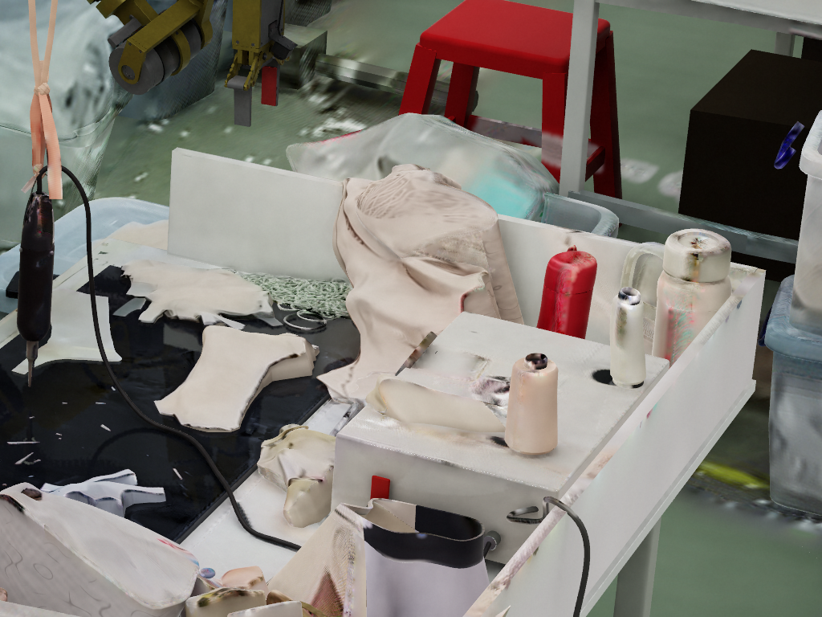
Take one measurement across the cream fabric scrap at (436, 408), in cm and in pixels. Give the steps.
Actual size ≈ 4.0 cm
Edges: (432, 424), (442, 391)
Size in the image = √((442 − 432)² + (424 − 391)²) = 34 px
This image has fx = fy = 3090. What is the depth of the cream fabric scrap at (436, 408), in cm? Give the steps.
Distance from the camera = focal length × actual size / size in the image = 3090 × 4.0 / 34 = 363.5 cm
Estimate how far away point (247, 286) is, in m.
4.079
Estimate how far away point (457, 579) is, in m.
3.314
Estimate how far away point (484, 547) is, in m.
3.435
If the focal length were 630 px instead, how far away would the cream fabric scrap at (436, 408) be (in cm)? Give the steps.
Distance from the camera = focal length × actual size / size in the image = 630 × 4.0 / 34 = 74.1 cm
